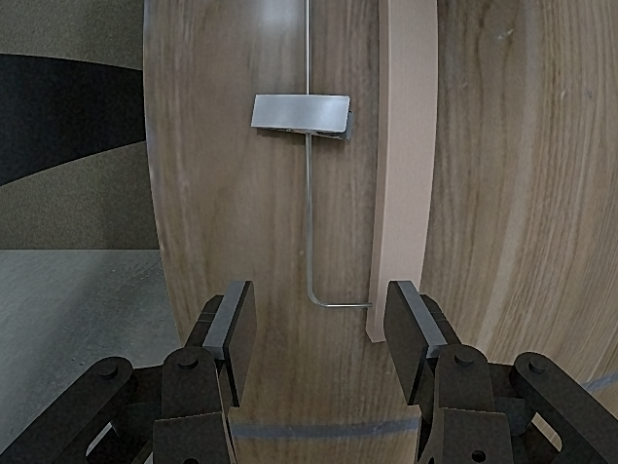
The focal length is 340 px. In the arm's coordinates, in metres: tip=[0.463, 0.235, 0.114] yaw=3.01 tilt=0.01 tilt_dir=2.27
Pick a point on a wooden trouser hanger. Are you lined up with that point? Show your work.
Wooden trouser hanger: pixel (321, 118)
Where the gripper would land: (315, 228)
Gap right in the picture ≈ 0.001 m
Gap up in the picture ≈ 0.060 m
Picture right, in the arm's axes = (cos(yaw), sin(yaw)) = (cos(3.01), sin(3.01)) = (-0.991, 0.131)
Picture up, in the arm's axes = (-sin(yaw), cos(yaw)) = (-0.131, -0.991)
Move = gap right · picture right + gap up · picture up = 0.001 · (-0.991, 0.131) + 0.060 · (-0.131, -0.991) = (-0.009, -0.059) m
New position = tip + move = (0.463, 0.235) + (-0.009, -0.059) = (0.454, 0.176) m
Length of the move = √((-0.009)² + (-0.059)²) = 0.060 m
Lined up (within 0.02 m)? 0.060 ≥ 0.02, so no
